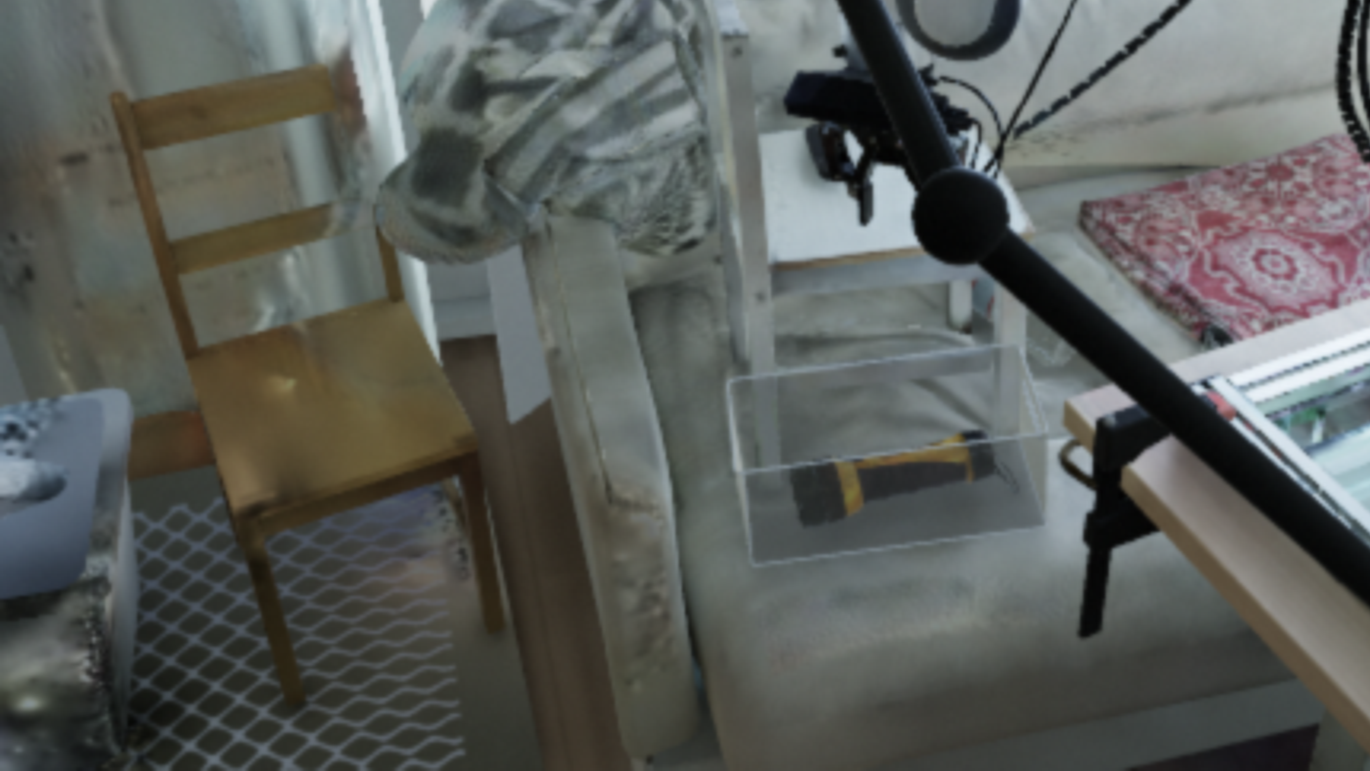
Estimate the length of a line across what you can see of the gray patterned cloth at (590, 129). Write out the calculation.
Actual size ≈ 9.2 cm
Edges: (569, 89), (608, 162)
Apparent size = √((608 - 569)² + (162 - 89)²) = 83 px
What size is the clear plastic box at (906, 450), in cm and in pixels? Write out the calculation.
Actual size ≈ 29.6 cm
Edges: (736, 473), (1047, 432)
Apparent size = √((1047 - 736)² + (473 - 432)²) = 314 px
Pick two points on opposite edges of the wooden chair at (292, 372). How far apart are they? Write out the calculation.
Actual size ≈ 27.4 cm
Edges: (197, 400), (423, 335)
Apparent size = √((423 - 197)² + (400 - 335)²) = 235 px
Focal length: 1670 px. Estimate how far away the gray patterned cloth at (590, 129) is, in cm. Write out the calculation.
Depth = focal length · actual size / apparent size = 1670 · 9.2 / 83 = 185.1 cm
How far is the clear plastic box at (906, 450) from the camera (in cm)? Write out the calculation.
Depth = focal length · actual size / apparent size = 1670 · 29.6 / 314 = 157.4 cm
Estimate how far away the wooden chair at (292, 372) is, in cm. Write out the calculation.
Depth = focal length · actual size / apparent size = 1670 · 27.4 / 235 = 194.7 cm
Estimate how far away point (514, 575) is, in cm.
221.6
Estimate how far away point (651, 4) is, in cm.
194.4
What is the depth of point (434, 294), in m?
2.602
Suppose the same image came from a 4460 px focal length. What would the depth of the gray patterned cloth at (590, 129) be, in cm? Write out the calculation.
Depth = focal length · actual size / apparent size = 4460 · 9.2 / 83 = 494.4 cm
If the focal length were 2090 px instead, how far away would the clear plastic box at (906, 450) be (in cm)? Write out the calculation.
Depth = focal length · actual size / apparent size = 2090 · 29.6 / 314 = 197.0 cm
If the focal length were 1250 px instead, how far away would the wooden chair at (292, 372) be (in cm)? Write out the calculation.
Depth = focal length · actual size / apparent size = 1250 · 27.4 / 235 = 145.7 cm
